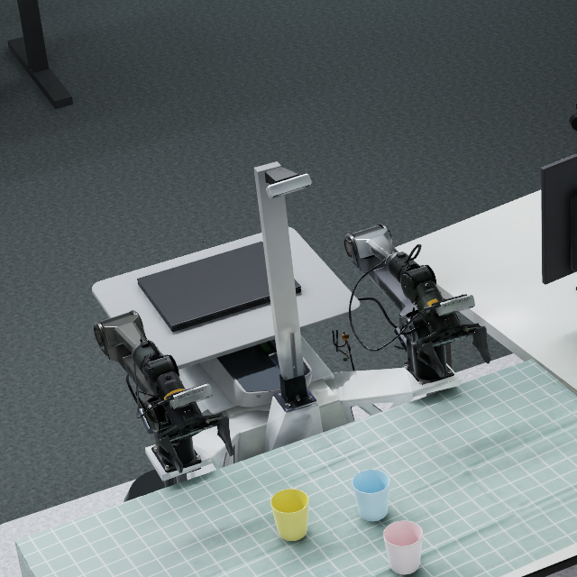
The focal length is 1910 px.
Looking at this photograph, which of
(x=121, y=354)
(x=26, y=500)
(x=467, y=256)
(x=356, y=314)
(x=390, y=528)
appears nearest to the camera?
(x=390, y=528)

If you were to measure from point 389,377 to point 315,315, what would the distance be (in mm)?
228

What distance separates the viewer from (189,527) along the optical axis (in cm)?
384.7

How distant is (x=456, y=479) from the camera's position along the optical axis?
3.905m

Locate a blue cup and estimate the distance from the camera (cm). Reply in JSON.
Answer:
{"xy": [373, 508], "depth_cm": 378.8}

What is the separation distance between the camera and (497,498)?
384.5cm

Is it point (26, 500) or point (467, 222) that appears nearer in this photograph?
point (467, 222)

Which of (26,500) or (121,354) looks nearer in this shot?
(121,354)

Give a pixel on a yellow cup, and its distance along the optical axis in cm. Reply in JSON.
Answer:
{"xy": [288, 521], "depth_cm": 374.7}

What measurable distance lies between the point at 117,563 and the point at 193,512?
203 millimetres

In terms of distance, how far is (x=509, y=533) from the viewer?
3.755 meters

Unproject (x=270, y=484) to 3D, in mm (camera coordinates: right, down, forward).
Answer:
(-38, 404, 3942)

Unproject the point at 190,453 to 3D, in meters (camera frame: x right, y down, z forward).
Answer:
(-0.203, 0.341, 3.963)

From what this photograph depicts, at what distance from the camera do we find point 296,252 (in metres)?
4.533

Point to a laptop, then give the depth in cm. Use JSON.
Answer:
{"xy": [199, 295], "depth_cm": 437.8}

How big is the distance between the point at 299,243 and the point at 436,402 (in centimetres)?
63.2

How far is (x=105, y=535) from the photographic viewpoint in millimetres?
3850

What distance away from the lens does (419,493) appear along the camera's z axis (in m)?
3.878

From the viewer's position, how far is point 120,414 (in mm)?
5420

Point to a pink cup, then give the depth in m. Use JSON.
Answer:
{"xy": [398, 537], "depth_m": 3.701}

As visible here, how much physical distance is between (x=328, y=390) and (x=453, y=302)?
46.8 cm
